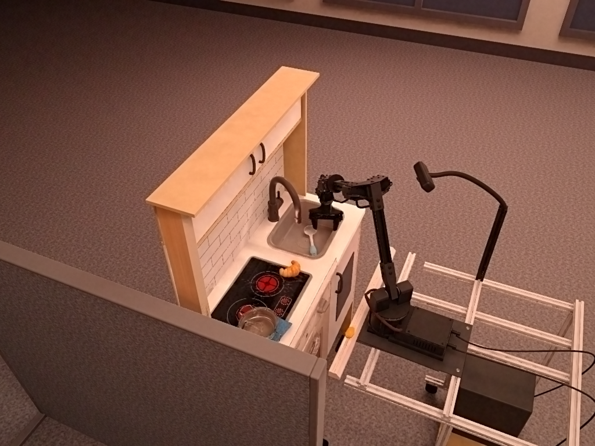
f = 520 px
The range from the camera to the pan seen at (264, 317) is 132 centimetres.
The camera is separated from pixel (383, 413) by 182 centimetres.
The camera's distance to the tap spout seen at (297, 215) is greater than its distance to pixel (193, 418) by 21 centimetres.
Pixel (197, 154) has a depth from the camera of 113 centimetres.
Measured from the camera, the closer of pixel (326, 407) and pixel (558, 234) is pixel (326, 407).
The direct distance between the tap spout seen at (297, 215) and the pan seen at (264, 317) works out to 32 centimetres.
In this image, the depth of pixel (469, 179) is roughly 119 centimetres.
